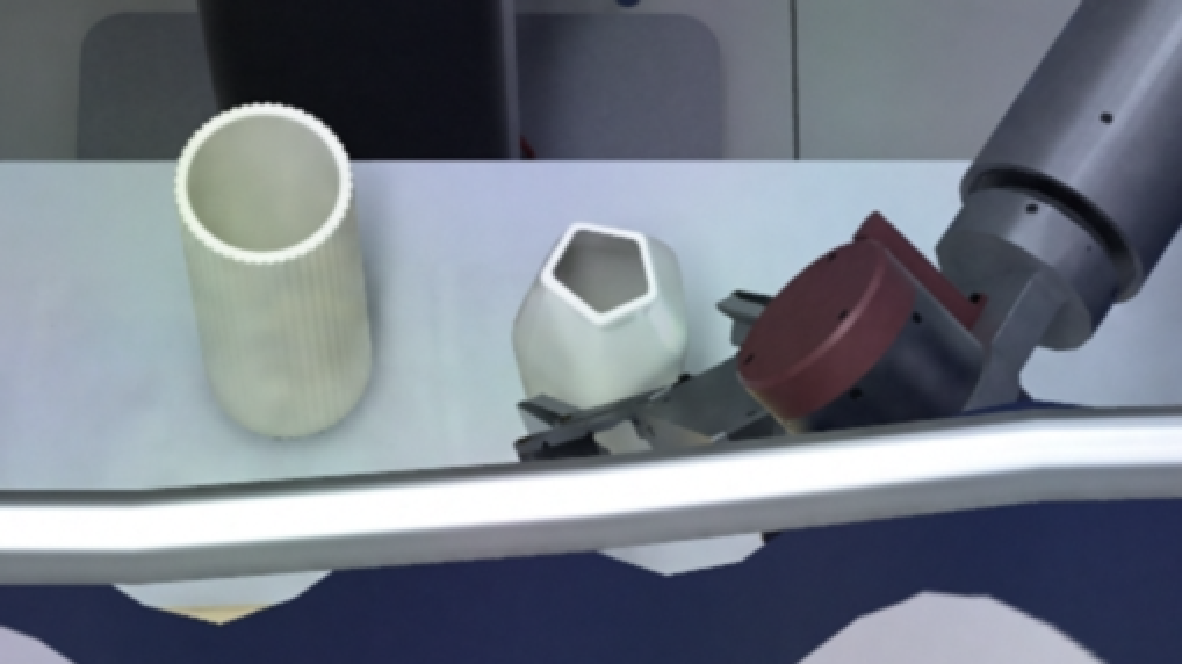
the white cylindrical vase seen at x=268, y=319 aperture needed (m):
0.08
